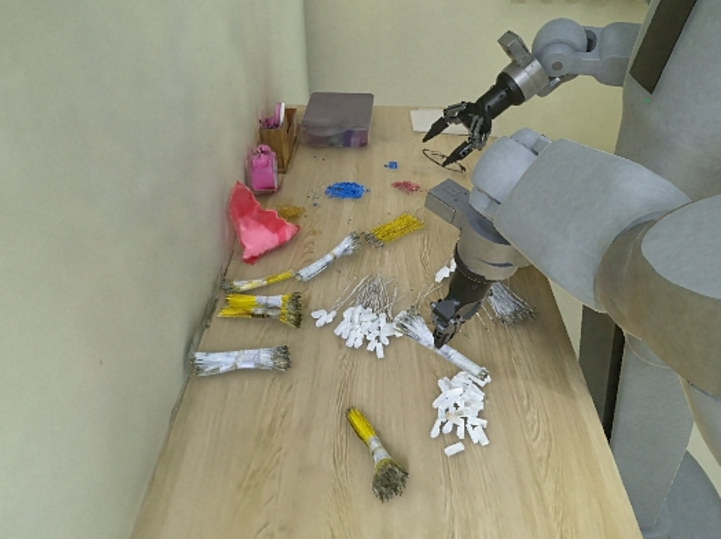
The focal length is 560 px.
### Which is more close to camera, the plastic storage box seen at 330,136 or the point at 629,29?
That's the point at 629,29.

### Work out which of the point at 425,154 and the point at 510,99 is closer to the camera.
That would be the point at 510,99.

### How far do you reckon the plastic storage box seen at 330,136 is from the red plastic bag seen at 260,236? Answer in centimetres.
My estimate is 47 cm.

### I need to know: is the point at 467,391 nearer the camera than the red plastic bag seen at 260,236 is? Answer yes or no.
Yes

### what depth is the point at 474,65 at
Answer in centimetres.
Its depth is about 231 cm.

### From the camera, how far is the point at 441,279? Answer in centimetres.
The depth is 103 cm.

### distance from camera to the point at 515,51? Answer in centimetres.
98 cm, roughly.

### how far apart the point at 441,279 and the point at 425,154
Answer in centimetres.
Looks like 49 cm.

